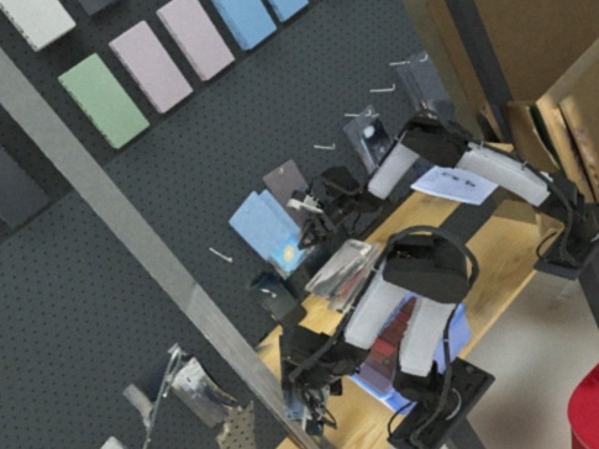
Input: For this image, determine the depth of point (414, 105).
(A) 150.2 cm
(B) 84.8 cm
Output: A
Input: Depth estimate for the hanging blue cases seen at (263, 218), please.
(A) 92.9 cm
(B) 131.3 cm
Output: B
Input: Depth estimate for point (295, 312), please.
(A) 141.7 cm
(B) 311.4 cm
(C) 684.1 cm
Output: A
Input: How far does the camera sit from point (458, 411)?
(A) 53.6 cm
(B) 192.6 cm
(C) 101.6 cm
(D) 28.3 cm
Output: C
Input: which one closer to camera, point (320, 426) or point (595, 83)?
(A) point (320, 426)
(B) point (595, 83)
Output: A
